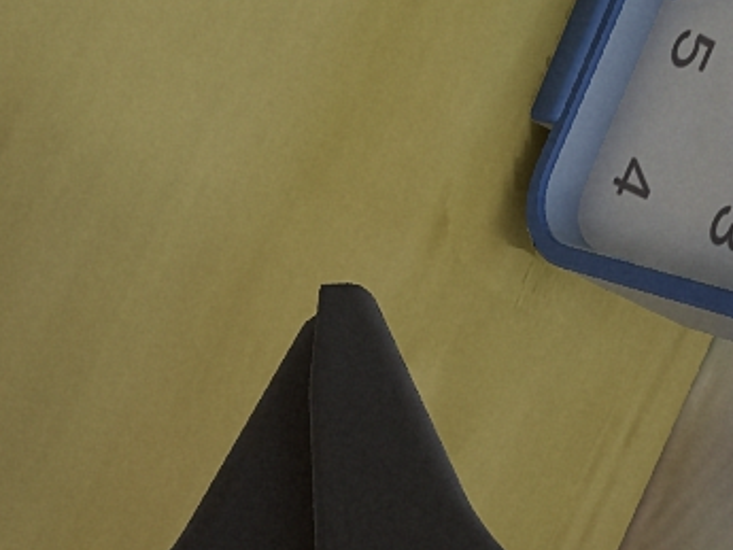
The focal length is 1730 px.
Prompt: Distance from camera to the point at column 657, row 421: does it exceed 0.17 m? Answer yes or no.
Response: yes

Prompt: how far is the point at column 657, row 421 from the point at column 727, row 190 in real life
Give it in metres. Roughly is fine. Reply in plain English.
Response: Somewhere around 0.09 m.

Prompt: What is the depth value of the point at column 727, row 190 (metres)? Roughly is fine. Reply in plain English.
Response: Roughly 0.33 m.

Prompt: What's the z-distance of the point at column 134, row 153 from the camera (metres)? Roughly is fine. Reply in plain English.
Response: It's roughly 0.32 m from the lens.

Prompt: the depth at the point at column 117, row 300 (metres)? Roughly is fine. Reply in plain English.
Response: Its depth is about 0.33 m.

